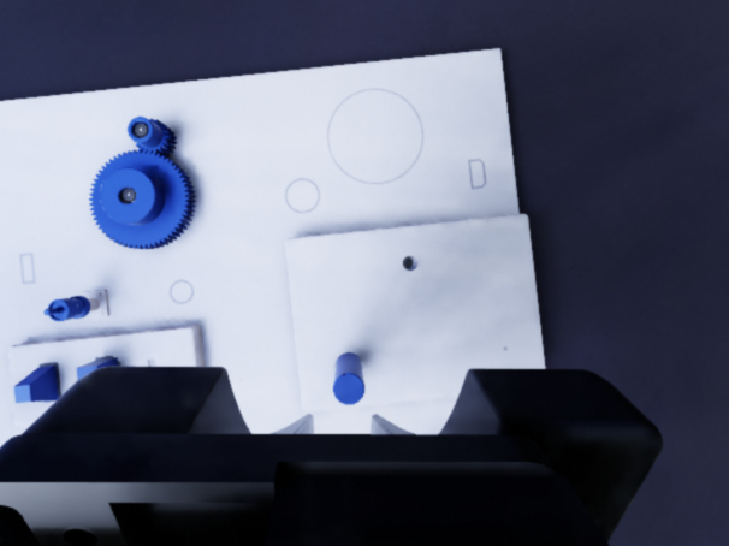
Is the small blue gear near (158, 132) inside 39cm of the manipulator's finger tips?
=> yes
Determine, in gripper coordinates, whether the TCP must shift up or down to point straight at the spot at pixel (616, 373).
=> Move the gripper down.
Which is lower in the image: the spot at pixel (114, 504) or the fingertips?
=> In the image, the spot at pixel (114, 504) appears lower than the fingertips.
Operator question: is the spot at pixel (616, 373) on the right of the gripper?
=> yes
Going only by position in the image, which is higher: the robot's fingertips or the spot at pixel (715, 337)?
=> The spot at pixel (715, 337) is higher in the image.
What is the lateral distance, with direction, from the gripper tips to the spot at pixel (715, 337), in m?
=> Something like 0.25m to the right.
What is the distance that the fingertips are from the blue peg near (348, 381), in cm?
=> Around 2cm, I'd say.
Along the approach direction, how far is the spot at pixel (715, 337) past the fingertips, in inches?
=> About 3in, forward only.
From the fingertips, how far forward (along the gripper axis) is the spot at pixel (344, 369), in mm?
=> The spot at pixel (344, 369): 23mm.
